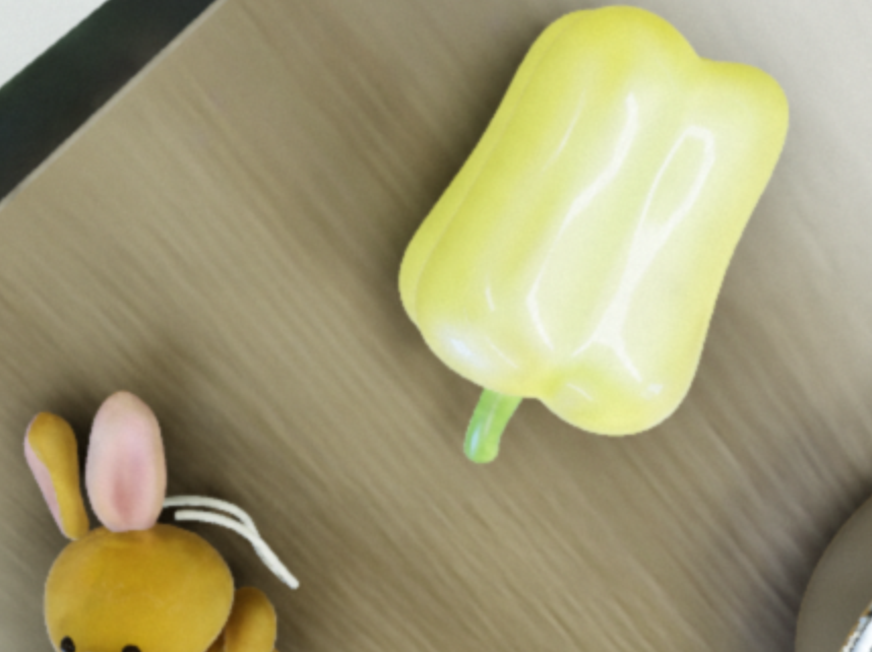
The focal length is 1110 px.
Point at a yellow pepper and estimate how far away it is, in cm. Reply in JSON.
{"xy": [531, 295], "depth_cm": 15.1}
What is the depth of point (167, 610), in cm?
19.3
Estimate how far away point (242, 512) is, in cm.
21.1
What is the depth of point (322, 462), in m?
0.212
